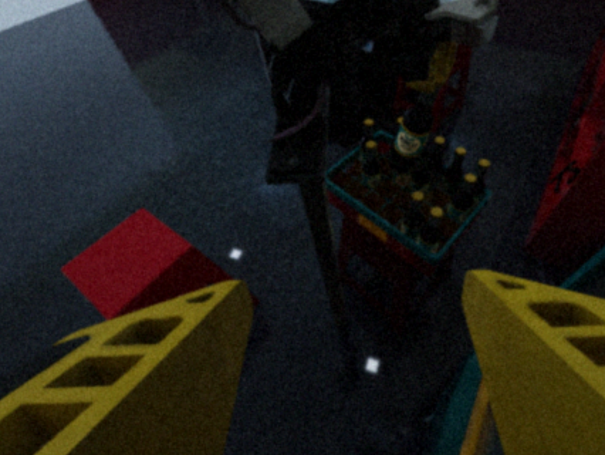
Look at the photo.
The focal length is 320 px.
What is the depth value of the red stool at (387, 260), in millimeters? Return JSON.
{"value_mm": 915}

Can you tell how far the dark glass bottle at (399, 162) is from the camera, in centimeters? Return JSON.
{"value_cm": 55.6}

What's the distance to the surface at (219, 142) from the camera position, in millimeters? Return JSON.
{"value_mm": 1942}

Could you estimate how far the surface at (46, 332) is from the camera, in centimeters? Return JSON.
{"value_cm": 147.7}

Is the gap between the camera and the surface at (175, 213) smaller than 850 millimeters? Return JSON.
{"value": false}

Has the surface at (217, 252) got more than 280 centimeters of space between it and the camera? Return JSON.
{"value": false}

